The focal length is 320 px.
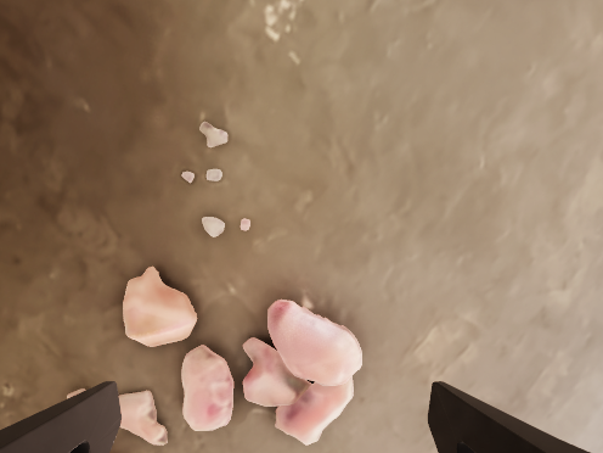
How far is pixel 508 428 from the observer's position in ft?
0.202

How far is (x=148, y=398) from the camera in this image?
193 mm

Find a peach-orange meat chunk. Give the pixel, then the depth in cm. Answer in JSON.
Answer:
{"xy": [158, 318], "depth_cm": 17.4}

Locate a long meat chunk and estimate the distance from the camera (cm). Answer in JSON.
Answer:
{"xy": [325, 342], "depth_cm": 17.1}

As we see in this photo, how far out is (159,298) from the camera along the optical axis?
0.175 metres

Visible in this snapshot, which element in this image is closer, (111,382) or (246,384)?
(111,382)

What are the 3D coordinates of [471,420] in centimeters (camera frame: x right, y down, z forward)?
(3.8, 4.5, 7.1)

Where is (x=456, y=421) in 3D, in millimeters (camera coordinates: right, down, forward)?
(37, 49, 77)

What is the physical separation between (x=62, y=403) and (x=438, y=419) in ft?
0.309

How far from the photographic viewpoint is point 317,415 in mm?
191

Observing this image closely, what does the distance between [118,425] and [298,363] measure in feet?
0.331

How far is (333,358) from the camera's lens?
0.565 ft

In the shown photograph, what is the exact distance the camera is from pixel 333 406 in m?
0.190

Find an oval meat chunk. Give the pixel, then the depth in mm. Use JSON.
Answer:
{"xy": [207, 380], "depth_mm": 179}

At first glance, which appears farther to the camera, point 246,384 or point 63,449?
point 246,384

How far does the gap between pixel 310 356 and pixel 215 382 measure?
2.44 inches

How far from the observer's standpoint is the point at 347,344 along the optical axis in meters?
0.179

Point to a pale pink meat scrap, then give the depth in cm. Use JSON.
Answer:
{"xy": [133, 412], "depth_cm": 18.9}

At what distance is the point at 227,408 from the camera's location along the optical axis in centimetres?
18.9

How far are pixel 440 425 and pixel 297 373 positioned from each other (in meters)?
0.103

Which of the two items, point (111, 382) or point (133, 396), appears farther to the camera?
point (133, 396)
